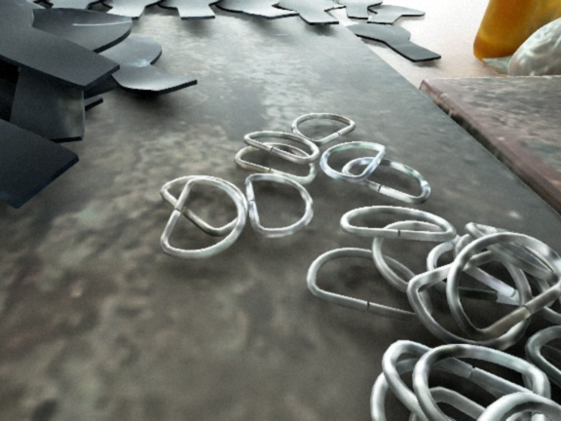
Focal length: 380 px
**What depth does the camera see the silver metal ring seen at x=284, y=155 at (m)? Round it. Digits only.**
0.11

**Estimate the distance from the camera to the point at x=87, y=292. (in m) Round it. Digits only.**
0.07

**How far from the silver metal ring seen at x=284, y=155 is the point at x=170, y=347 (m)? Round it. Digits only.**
0.06

